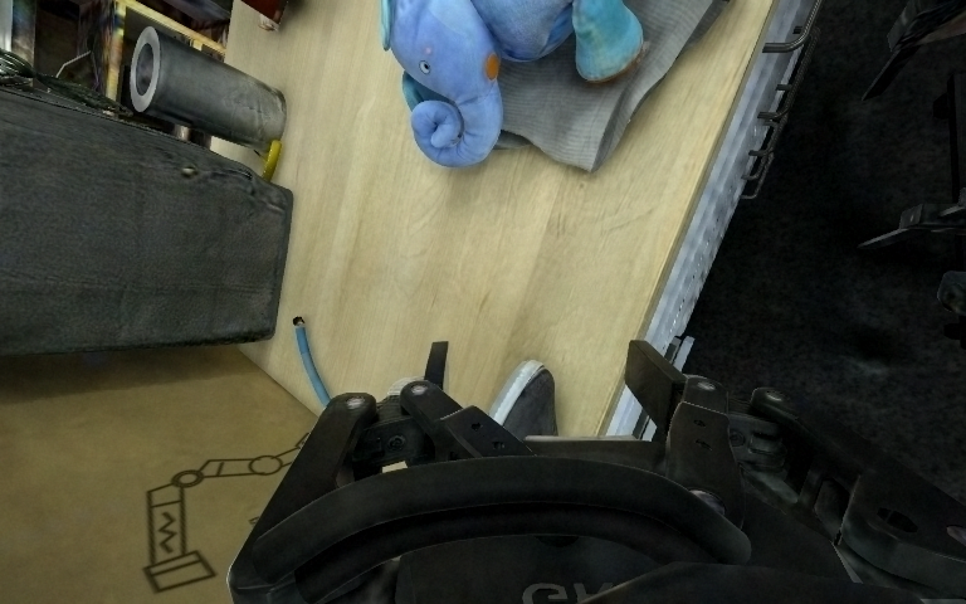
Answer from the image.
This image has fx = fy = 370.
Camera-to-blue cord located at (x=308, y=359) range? about 51.9 centimeters
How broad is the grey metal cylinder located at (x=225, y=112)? about 10.0 centimeters
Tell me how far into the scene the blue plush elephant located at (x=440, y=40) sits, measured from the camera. about 26.1 centimeters
